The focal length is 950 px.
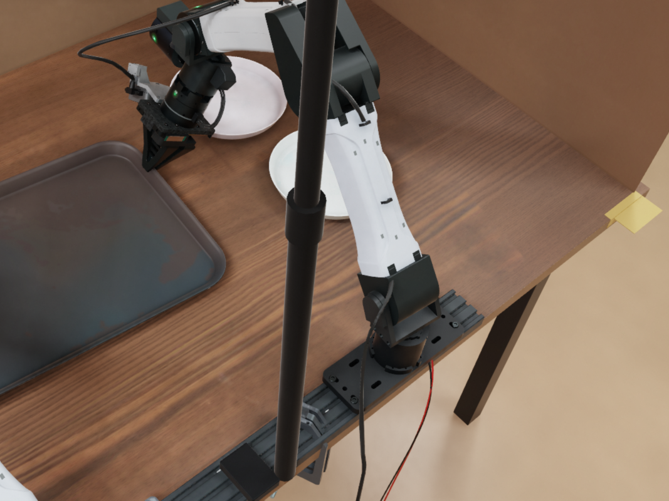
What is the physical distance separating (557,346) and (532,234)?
0.904 meters

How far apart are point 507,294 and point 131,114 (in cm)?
63.5

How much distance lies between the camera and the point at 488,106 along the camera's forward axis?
159.5cm

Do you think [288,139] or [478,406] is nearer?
[288,139]

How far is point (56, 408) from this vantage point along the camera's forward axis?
113.2 cm

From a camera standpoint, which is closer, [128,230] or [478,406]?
[128,230]

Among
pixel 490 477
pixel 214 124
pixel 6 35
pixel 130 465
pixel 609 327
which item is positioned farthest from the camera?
pixel 609 327

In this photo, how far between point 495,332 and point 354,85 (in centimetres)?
91.5

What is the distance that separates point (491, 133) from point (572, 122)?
0.426 ft

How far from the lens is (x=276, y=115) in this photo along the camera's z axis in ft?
4.925

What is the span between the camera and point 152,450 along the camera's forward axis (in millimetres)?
1114

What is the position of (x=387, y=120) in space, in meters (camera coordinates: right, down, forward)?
(0.086, -0.211, 1.539)

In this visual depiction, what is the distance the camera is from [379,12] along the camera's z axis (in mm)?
1722

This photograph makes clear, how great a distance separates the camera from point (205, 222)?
135.0 centimetres

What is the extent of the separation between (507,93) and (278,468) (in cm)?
82.3

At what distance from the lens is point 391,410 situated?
6.831ft

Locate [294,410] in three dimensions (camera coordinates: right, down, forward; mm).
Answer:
(-40, 162, 960)

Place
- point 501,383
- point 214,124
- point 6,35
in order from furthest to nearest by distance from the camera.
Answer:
point 501,383
point 6,35
point 214,124

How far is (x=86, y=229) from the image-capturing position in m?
1.301

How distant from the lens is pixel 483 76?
5.333 ft

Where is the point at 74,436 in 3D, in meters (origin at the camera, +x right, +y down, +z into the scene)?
(-0.306, 0.220, 1.112)

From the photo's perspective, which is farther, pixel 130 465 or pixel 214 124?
pixel 214 124

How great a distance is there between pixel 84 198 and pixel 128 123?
0.579 ft
